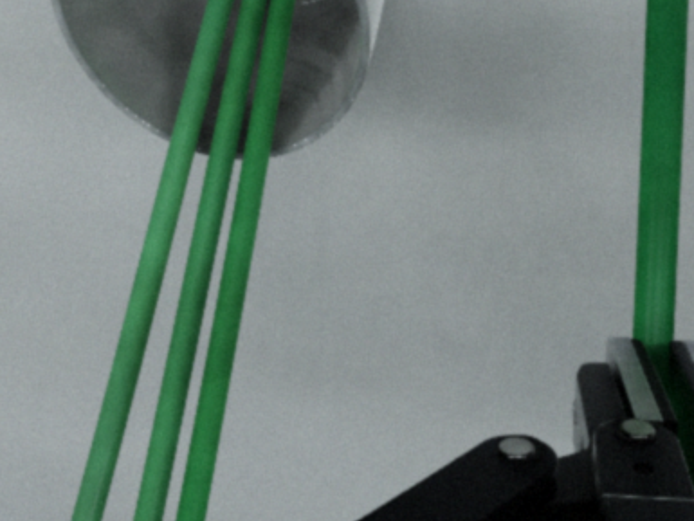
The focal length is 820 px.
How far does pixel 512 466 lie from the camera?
11.1 cm

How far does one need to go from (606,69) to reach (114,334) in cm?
30.2

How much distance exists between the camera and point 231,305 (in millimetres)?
249

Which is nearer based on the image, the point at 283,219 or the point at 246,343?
the point at 283,219

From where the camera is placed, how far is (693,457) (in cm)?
13.3

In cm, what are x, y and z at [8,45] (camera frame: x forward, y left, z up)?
(37.5, 14.3, 9.1)

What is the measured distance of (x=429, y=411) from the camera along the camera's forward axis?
477mm

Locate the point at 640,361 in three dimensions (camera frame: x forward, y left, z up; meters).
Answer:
(0.146, -0.054, -0.019)

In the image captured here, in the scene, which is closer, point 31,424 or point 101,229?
point 101,229

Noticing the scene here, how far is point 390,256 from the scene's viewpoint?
411 mm

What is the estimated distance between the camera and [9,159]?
0.413 metres

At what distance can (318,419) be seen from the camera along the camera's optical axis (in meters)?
0.496

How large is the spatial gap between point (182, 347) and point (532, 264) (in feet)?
0.671

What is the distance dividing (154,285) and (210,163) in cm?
4.2

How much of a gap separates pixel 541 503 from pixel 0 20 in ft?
1.106

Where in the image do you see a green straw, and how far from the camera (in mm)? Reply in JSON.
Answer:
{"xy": [655, 334], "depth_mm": 154}

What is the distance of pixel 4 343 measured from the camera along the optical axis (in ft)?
1.629

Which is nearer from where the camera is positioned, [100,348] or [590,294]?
[590,294]
